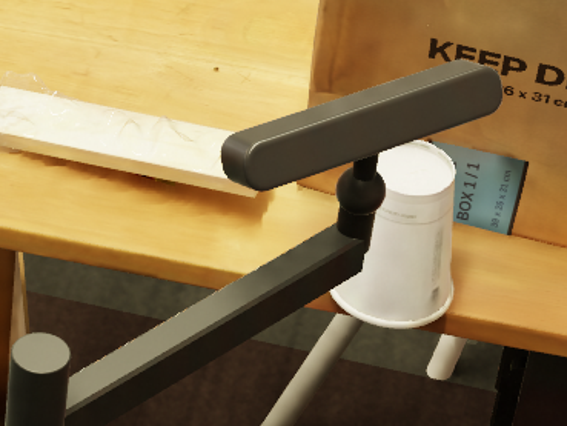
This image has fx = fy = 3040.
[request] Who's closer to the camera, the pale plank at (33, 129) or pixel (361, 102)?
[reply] pixel (361, 102)
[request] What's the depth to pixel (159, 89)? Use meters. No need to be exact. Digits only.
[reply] 2.2
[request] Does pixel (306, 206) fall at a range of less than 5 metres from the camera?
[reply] Yes.
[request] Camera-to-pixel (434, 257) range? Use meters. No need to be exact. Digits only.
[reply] 2.0
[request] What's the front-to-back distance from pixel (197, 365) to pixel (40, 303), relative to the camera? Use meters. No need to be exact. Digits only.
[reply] 1.6
